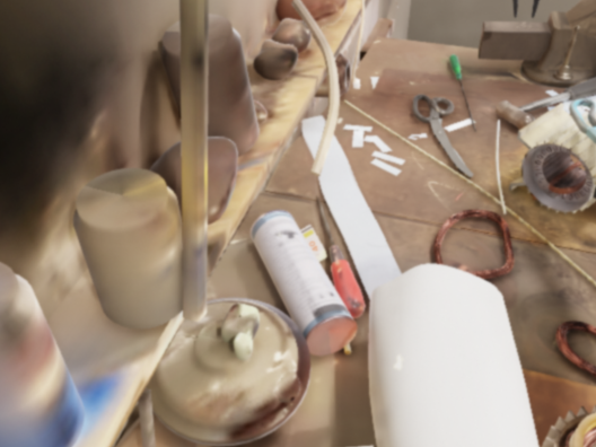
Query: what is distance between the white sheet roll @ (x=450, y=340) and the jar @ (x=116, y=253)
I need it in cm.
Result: 34.6
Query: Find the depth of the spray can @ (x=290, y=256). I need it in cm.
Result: 78.1
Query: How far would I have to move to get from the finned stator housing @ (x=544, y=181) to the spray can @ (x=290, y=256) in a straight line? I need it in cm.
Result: 42.9
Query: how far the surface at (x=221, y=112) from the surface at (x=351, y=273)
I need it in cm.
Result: 31.0
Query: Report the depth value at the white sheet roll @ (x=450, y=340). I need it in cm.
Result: 61.0
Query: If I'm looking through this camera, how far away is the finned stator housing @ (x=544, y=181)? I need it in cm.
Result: 94.4
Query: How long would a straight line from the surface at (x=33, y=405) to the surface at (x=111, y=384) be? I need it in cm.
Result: 9.5
